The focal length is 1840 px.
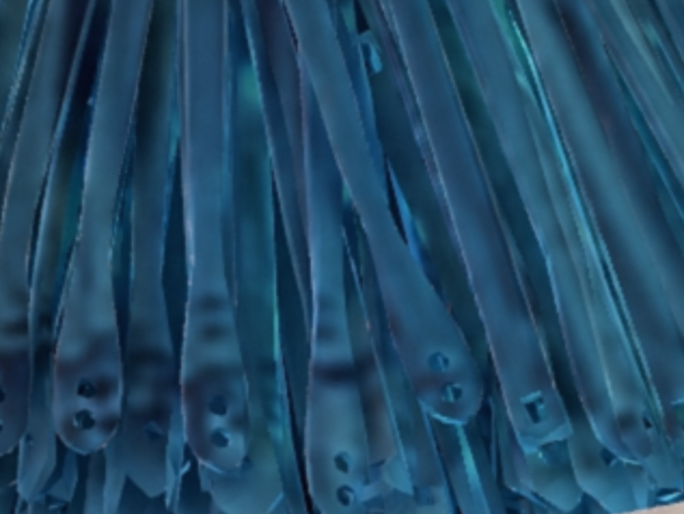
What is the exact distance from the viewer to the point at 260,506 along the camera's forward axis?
29.2 centimetres

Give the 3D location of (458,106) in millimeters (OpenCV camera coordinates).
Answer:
(19, -25, 305)

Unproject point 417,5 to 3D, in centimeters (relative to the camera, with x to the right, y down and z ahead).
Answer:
(1.3, -4.3, 31.4)

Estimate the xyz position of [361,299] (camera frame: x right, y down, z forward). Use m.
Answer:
(0.003, 0.007, 0.305)

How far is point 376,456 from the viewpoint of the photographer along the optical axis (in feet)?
0.951

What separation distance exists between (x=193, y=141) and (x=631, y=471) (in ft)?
0.301

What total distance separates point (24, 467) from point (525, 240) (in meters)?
0.089

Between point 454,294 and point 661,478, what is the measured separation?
0.183 feet

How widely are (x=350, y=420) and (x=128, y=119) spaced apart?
6.8 centimetres

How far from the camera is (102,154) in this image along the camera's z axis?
313mm

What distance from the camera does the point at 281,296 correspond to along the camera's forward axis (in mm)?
327

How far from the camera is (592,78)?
0.998 ft

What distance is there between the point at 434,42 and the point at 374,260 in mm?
39

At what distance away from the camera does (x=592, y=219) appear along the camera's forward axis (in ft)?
0.968

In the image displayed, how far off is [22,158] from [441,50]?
0.241 ft

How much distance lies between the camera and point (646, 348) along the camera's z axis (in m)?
0.285

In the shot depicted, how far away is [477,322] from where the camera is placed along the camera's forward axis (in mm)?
313

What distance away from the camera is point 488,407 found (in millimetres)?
318
